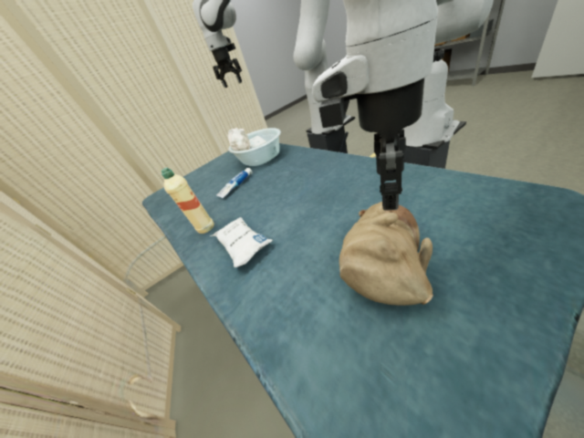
Are the camera and the white wipes pack located at (242, 252) more than 80 cm apart? Return a boolean. -> false
does the yellow bottle located at (191, 201) exceed 32 cm in distance from the camera
Return a boolean. -> true
Looking at this photo, what's the depth of the pale blue basin located at (259, 151)? Round it. Use a full sentence. -> The photo places the pale blue basin located at (259, 151) at a depth of 98 cm.
Find out if the brown plush toy located at (392, 238) is farther than 15 cm from the camera
Return a boolean. -> true
Work out how far the point at (115, 188) is from the camera's viewpoint. Round it. Use a full sentence. -> Along the camera's viewing axis, the point at (115, 188) is 131 cm out.
Need the farther of the point at (364, 14) and the point at (93, 71) from the camera. Use a full sentence. -> Comparing the point at (93, 71) and the point at (364, 14), the more distant object is the point at (93, 71).
Please compare the point at (532, 199) and the point at (104, 204) and say which is nearer to the camera. Use a full sentence. -> Measured from the camera, the closer of the point at (532, 199) and the point at (104, 204) is the point at (532, 199).
